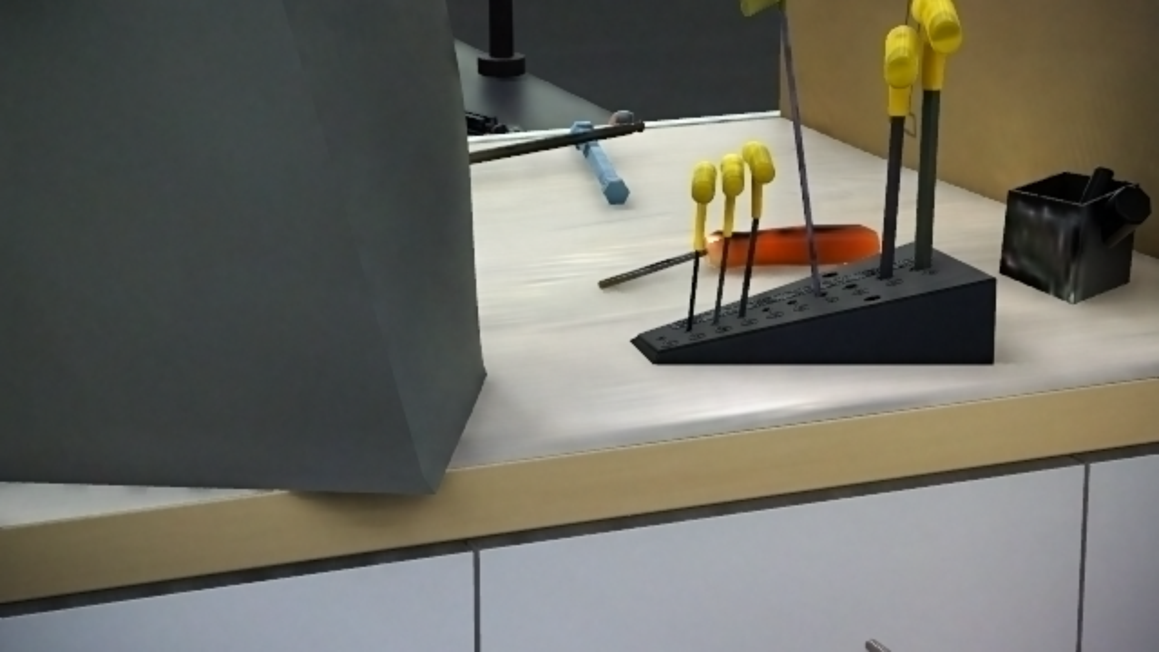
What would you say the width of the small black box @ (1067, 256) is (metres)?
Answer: Around 0.09m across.
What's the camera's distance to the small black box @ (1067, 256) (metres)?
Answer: Estimated at 1.84m.
